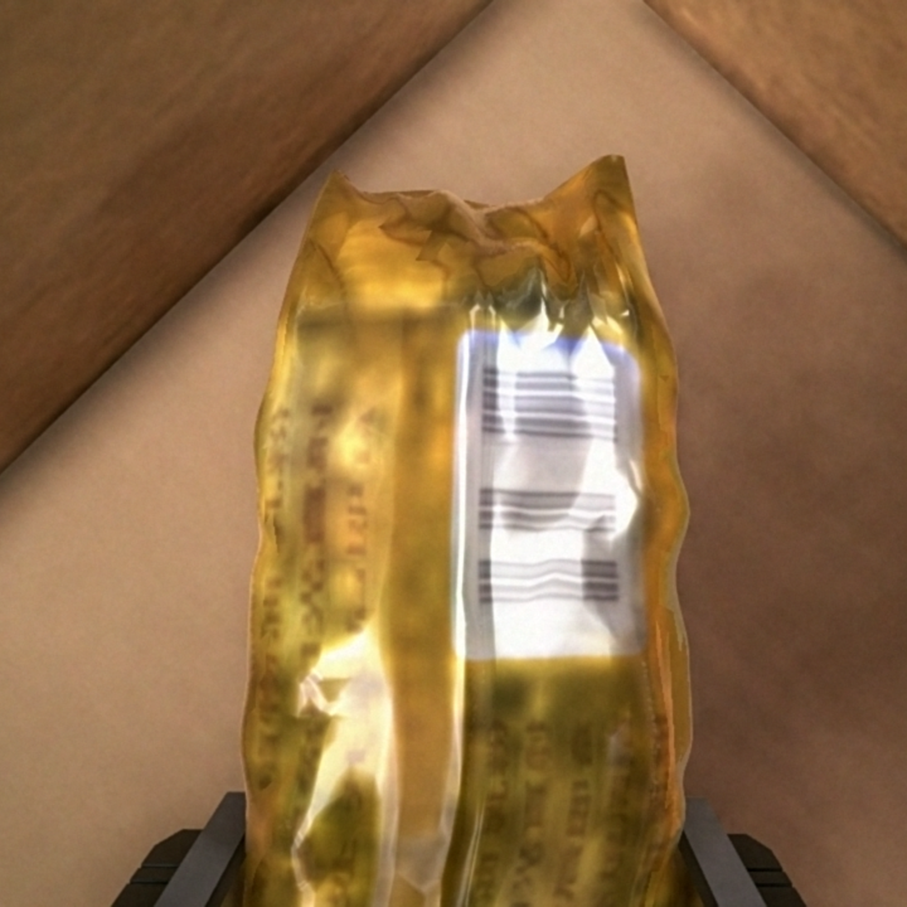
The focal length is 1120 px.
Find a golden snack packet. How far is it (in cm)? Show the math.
Pixel: (533, 639)
Endpoints: (258, 530), (686, 530)
Size in pixels = 686 − 258 = 428 px
Actual size ≈ 4.9 cm
Distance = focal length × actual size / size in pixels = 1120 × 4.9 / 428 = 12.8 cm
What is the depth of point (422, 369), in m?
0.129
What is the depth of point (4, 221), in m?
0.149
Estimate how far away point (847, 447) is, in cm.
21.3
